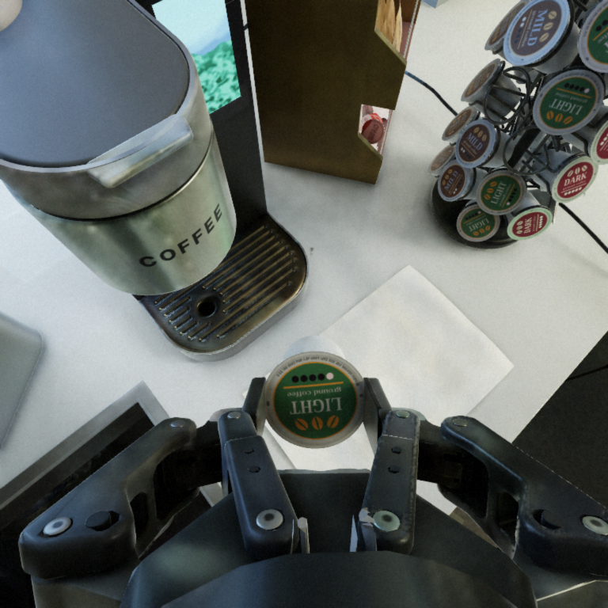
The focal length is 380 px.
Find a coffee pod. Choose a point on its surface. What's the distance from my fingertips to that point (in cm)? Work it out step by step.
Where the fingertips would meet: pixel (314, 395), depth ≈ 18.5 cm
Coffee pod: pixel (333, 387), depth ≈ 17.6 cm
Forward = object depth − fingertip depth = 17.6 − 18.5 = -0.9 cm
Right of the fingertips ≈ 0.9 cm
Down from the fingertips ≈ -0.6 cm
Total distance = √(forward² + right² + down²) = √((-0.9)² + 0.9² + (-0.6)²) = 1.4 cm
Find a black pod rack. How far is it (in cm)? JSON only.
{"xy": [445, 212], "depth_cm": 53.3}
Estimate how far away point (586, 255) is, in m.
0.530
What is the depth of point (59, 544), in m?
0.081
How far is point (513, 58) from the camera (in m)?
0.322
